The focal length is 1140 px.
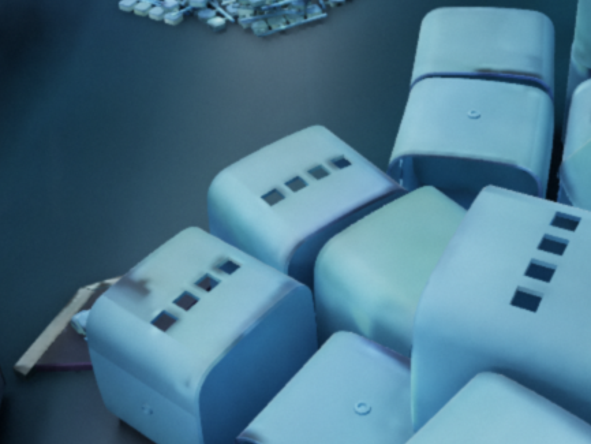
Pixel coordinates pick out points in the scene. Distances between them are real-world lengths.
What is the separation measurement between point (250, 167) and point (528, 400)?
0.23 meters

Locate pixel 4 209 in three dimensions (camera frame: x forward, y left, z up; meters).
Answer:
(0.646, 0.164, 0.007)

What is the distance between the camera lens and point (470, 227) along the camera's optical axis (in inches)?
15.24

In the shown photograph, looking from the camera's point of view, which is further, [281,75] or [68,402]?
[281,75]

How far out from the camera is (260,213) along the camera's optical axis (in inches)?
20.41

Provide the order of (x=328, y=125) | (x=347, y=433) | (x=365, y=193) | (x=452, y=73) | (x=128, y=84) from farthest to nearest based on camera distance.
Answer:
(x=128, y=84) → (x=328, y=125) → (x=452, y=73) → (x=365, y=193) → (x=347, y=433)

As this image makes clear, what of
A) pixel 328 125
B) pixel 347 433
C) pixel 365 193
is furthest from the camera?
pixel 328 125

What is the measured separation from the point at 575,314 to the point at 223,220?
0.728 feet

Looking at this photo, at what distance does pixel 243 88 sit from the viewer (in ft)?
2.36

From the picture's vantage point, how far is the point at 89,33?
0.78m

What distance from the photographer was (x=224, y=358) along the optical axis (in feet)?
1.49

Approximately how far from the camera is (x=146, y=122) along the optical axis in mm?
700

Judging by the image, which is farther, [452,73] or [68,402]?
[452,73]

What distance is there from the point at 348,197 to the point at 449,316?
162 millimetres

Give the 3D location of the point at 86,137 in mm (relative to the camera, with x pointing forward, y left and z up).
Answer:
(692, 126, 51)

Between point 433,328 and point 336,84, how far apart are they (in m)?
0.37

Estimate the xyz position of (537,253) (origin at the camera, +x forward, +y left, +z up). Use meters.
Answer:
(0.376, -0.079, -0.010)

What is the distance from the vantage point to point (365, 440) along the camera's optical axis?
0.42 m

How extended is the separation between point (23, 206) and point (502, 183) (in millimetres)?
268

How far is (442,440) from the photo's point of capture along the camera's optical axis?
1.103 ft

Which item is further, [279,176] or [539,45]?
[539,45]

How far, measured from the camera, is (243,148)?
2.213ft

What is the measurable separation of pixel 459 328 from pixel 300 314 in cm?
13.7
